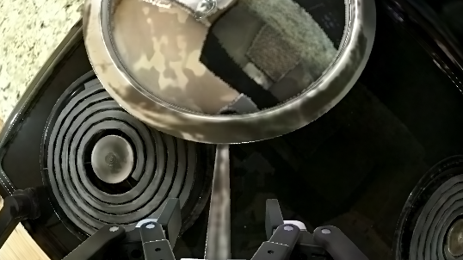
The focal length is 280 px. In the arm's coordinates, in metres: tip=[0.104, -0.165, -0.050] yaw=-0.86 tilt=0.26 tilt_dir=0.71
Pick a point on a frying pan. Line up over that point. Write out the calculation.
Frying pan: at (219, 239)
Spot straight below the gripper: (225, 199)
Gap right in the image ≈ -0.005 m
Gap up in the image ≈ -0.034 m
Image right, in the arm's axes = (cos(yaw), sin(yaw)) = (cos(-0.86), sin(-0.86)) = (0.652, -0.758)
Image up, in the arm's axes = (-sin(yaw), cos(yaw)) = (0.758, 0.652)
Move = gap right × image right + gap up × image up = -0.005 × (0.652, -0.758) + (-0.034) × (0.758, 0.652) = (-0.029, -0.018) m
Target = tip + move = (0.104, -0.165) + (-0.029, -0.018) = (0.075, -0.183) m
Distance to move = √((-0.029)² + (-0.018)²) = 0.034 m
Lined up to begin with (within 0.02 m)? 0.034 ≥ 0.02, so no
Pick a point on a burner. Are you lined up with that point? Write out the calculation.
Burner: at (108, 163)
Spot straight below the gripper: (225, 199)
Gap right in the image ≈ -0.135 m
Gap up in the image ≈ 0.026 m
Image right, in the arm's axes = (cos(yaw), sin(yaw)) = (cos(-0.86), sin(-0.86)) = (0.652, -0.758)
Image up, in the arm's axes = (-sin(yaw), cos(yaw)) = (0.758, 0.652)
Move = gap right × image right + gap up × image up = -0.135 × (0.652, -0.758) + 0.026 × (0.758, 0.652) = (-0.068, 0.119) m
Target = tip + move = (0.104, -0.165) + (-0.068, 0.119) = (0.036, -0.046) m
Distance to move = √((-0.068)² + 0.119²) = 0.137 m
Lined up (within 0.02 m)? 0.137 ≥ 0.02, so no
